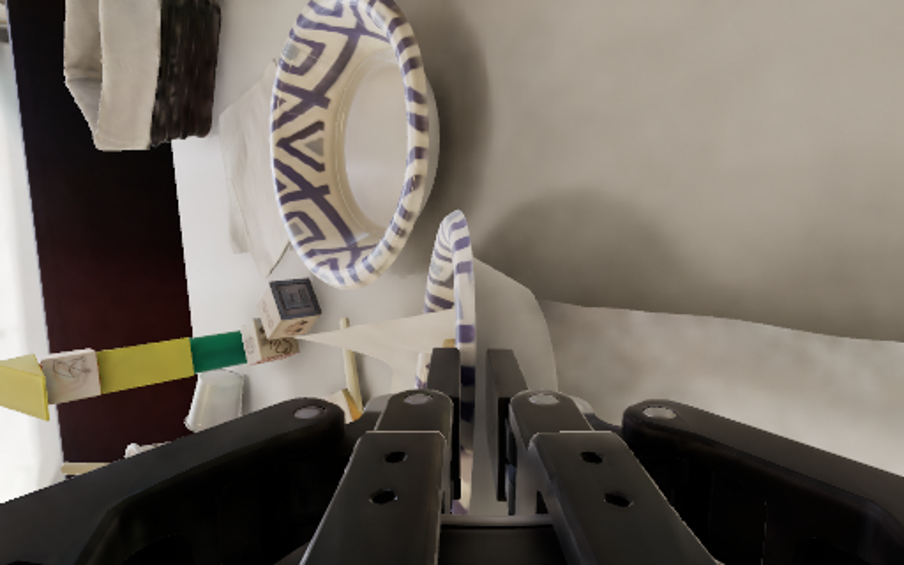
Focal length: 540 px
the patterned paper bowl at (355,60) depth along approach from the jaw tips:
7.1 inches
the yellow roof block at (25,373) lateral displacement from the fingertips:
10.6 inches left
claw tip to the white napkin at (239,242) distance:
15.0 inches
the letter block at (278,311) along-axis distance ahead of gripper:
8.4 inches
end effector line-up move for the patterned paper bowl at (355,60):
2.3 inches left, then 5.0 inches up
the spoon at (354,387) left/right of gripper:
left
the letter block at (278,311) lateral displacement from the fingertips:
4.7 inches left
